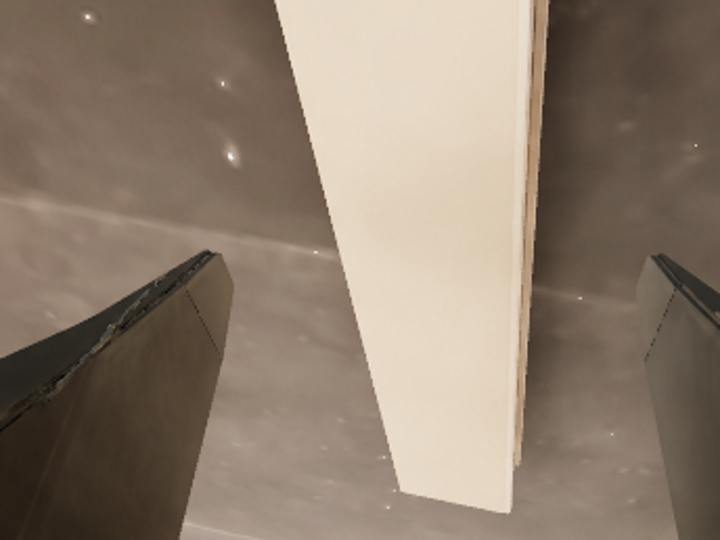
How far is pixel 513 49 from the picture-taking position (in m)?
0.116

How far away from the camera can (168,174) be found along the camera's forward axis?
207mm

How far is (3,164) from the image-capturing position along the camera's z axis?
224 millimetres

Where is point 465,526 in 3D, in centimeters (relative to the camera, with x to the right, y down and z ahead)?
(4.6, 10.8, 37.2)

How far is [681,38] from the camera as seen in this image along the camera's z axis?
0.130 metres

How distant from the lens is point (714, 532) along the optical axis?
0.111 m

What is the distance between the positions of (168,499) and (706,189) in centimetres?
10.7

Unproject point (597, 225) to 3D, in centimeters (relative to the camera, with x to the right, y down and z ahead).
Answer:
(5.0, -0.9, 17.6)

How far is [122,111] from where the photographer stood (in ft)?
0.627

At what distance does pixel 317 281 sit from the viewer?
9.04 inches

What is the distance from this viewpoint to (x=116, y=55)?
0.577 feet

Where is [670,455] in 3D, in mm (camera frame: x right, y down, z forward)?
(48, 29, 130)

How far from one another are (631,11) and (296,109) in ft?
0.233

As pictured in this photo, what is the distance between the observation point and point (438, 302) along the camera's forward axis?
18.0 centimetres
